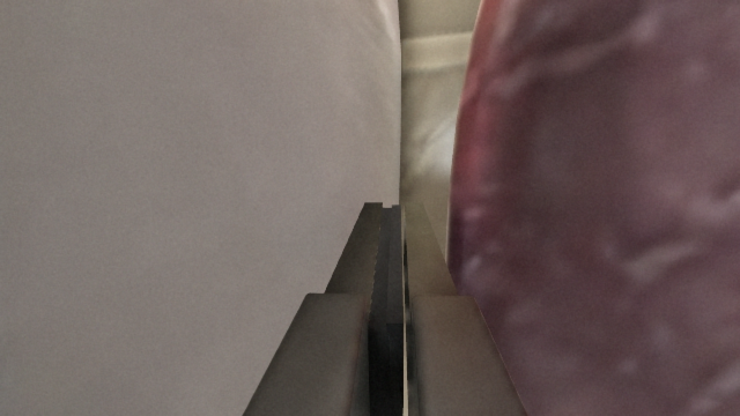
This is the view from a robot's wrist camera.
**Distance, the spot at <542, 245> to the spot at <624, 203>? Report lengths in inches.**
0.6 inches.

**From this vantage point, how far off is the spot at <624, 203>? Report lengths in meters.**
0.058 meters.

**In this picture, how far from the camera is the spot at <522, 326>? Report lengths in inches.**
2.6 inches.

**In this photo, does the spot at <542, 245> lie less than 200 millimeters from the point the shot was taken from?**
Yes.

